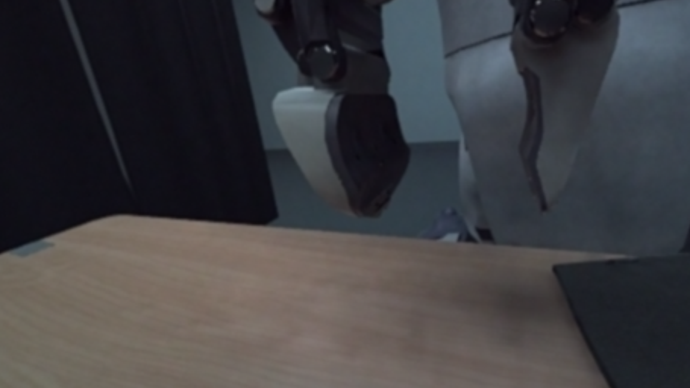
how much farther the surface at (170, 253) is than the surface at (378, 256)	59 millimetres
distance from the surface at (378, 256) to the surface at (170, 253)	162 millimetres
the surface at (108, 29) depth value	1177 millimetres
the surface at (446, 256) or the surface at (499, 15) in front	The surface at (446, 256)
the surface at (680, 181) distance from viewpoint	201 millimetres
the surface at (640, 44) depth	188 millimetres
